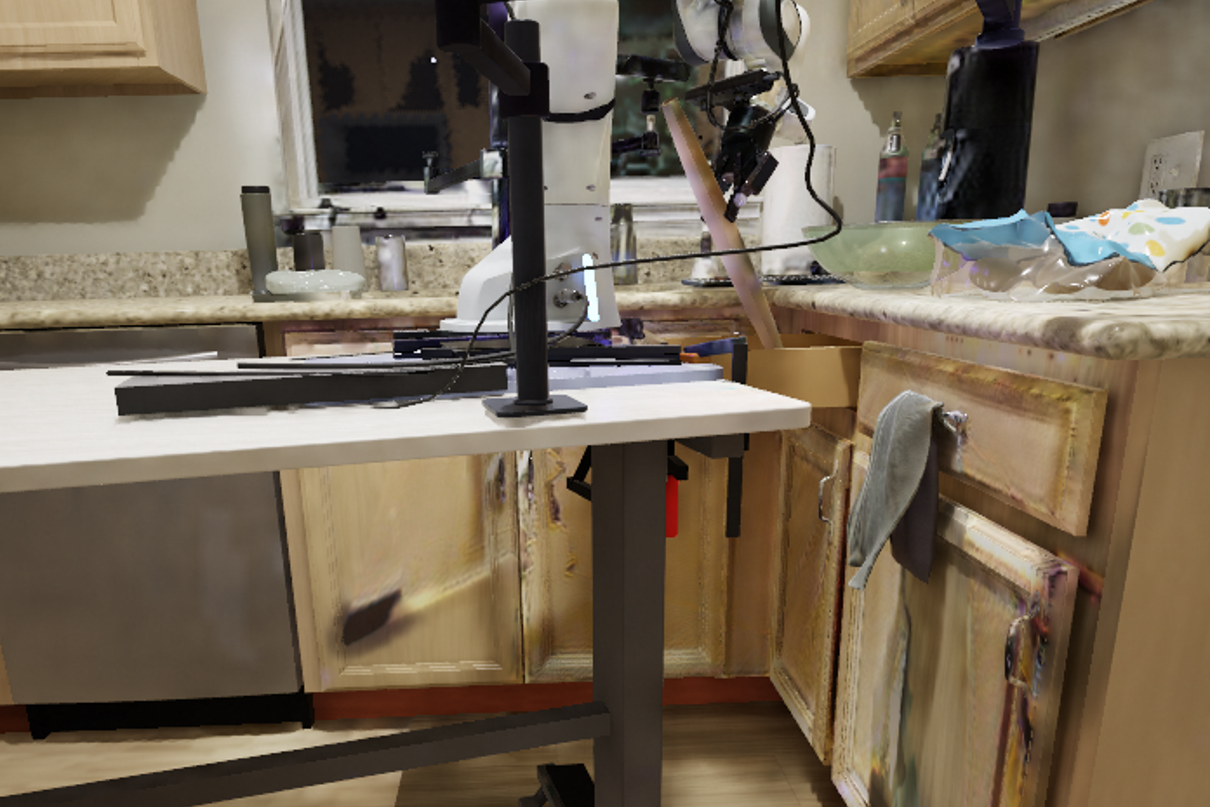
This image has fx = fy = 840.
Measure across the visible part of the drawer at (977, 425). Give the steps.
Actual span ≈ 13.6 cm
Endpoints: (965, 483), (990, 365)
Span in pixels = sqrt((990 - 965)^2 + (483 - 365)^2) = 121 px
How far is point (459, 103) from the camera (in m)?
2.086
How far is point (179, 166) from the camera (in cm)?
205.0
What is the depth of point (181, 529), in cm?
165.2
